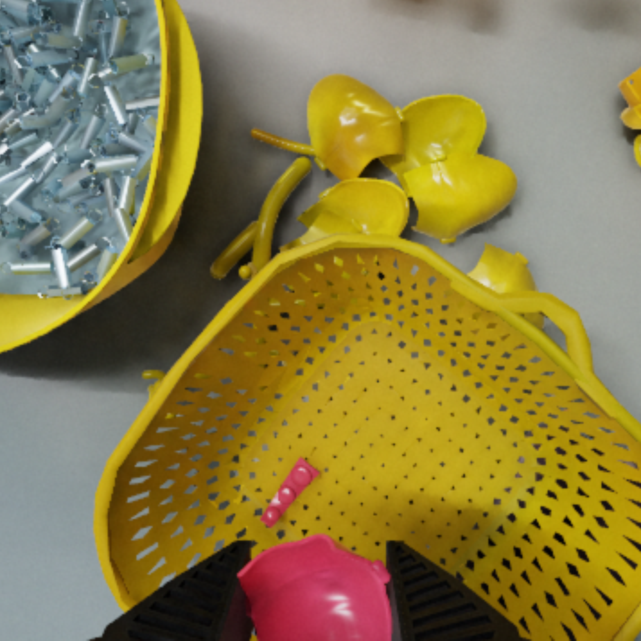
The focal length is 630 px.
Pointing the fingers straight at the yellow plastic shell @ x=437, y=185 calls for a shift of 4.4cm right and 11.5cm up.
I can touch the yellow tub @ x=0, y=316 with my fingertips by moving 11.2cm left, 6.8cm up and 5.2cm forward.
